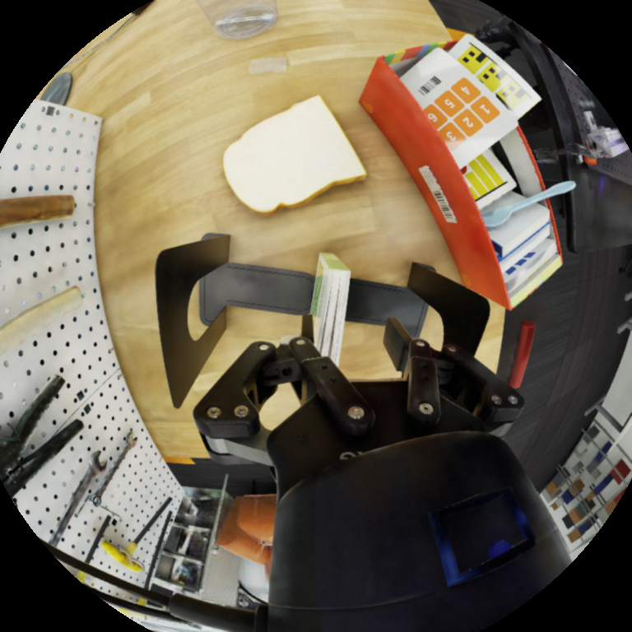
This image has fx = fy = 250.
Input: Which one is more in the foreground, the point at (234,541) or the light blue spoon at (502,215)?
Output: the light blue spoon at (502,215)
Input: How far into the scene is the black pliers at (55,387), counting from the camera?
Output: 156 millimeters
Input: The red box at (425,161) is how far from the camera?
Output: 182 millimeters
Input: What's the camera depth reading for the point at (178,280)?
Output: 145 millimeters
Input: From the light blue spoon at (502,215), how far is the black pliers at (55,387)?
Output: 512 millimeters
Input: For this image, is the camera closer to the point at (202,355) or not, when compared with the point at (342,293)? Answer yes or no.
Output: no
Input: Could you estimate how far the point at (164,156) is from the camera?
Output: 212 millimeters
